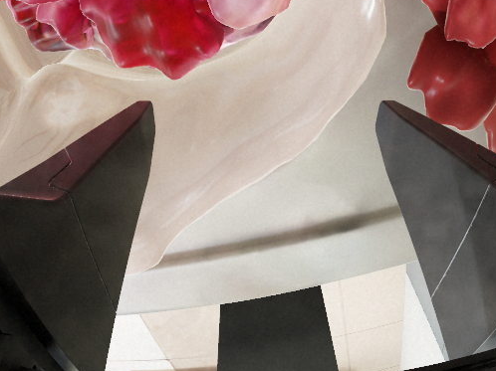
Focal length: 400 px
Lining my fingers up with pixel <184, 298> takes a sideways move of 5.4cm left.
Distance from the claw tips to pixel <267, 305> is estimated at 44.4cm.
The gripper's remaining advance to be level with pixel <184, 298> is 7.4cm.
